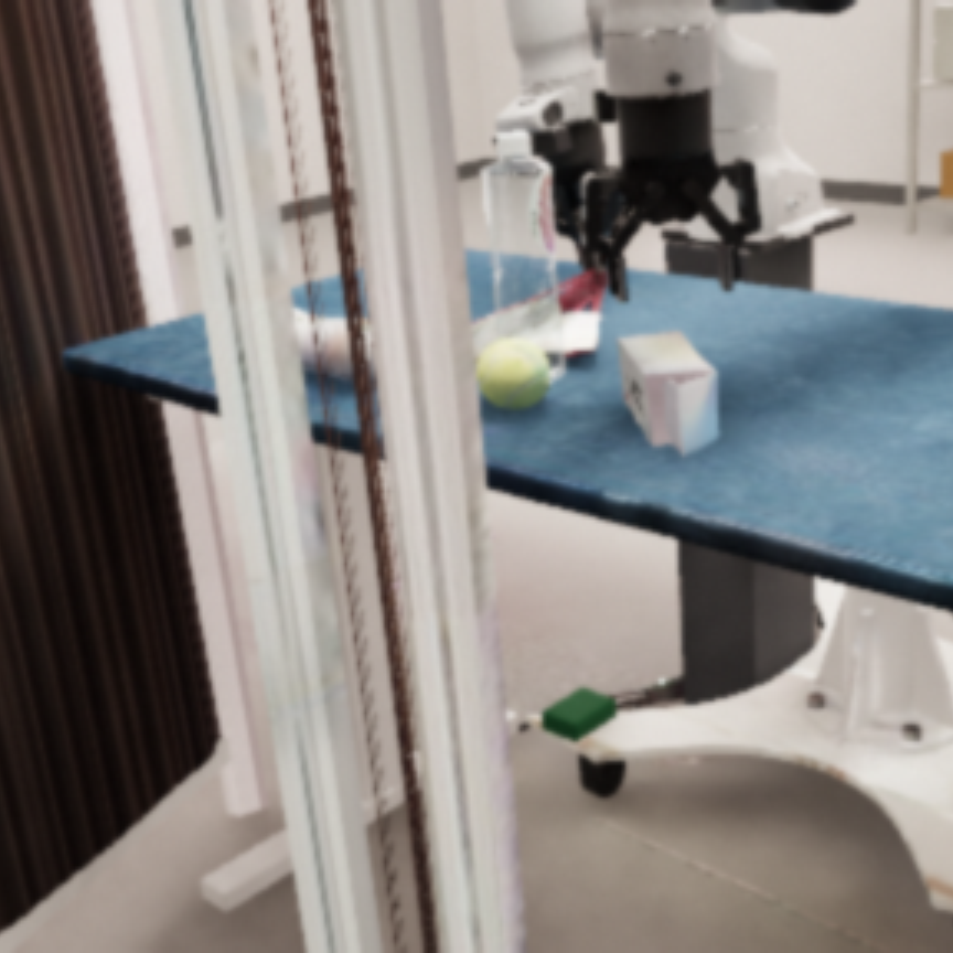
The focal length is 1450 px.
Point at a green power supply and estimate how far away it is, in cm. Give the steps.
Pixel: (584, 713)
Edge pixels: (552, 731), (607, 695)
Apparent size = √((607 − 552)² + (731 − 695)²) = 66 px
Actual size ≈ 9.3 cm
Depth = focal length × actual size / apparent size = 1450 × 9.3 / 66 = 204.3 cm
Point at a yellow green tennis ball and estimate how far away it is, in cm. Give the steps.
Pixel: (517, 365)
Edge pixels: (512, 337), (512, 409)
Apparent size = 409 − 337 = 72 px
Actual size ≈ 6.3 cm
Depth = focal length × actual size / apparent size = 1450 × 6.3 / 72 = 126.9 cm
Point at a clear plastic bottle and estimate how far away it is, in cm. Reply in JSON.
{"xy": [524, 256], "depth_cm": 131.9}
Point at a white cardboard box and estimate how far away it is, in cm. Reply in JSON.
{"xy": [686, 392], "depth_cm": 114.2}
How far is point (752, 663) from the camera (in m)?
2.059
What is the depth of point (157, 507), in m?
1.789
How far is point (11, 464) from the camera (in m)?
1.560
